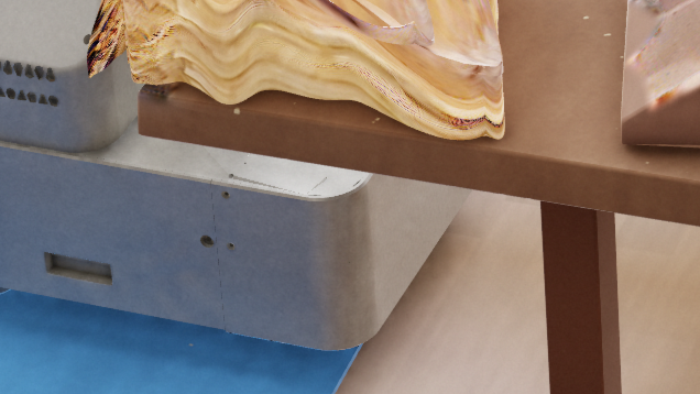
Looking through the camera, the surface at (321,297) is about 4.6 m away.
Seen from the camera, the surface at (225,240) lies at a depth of 4.6 m.
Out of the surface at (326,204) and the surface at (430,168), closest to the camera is the surface at (430,168).
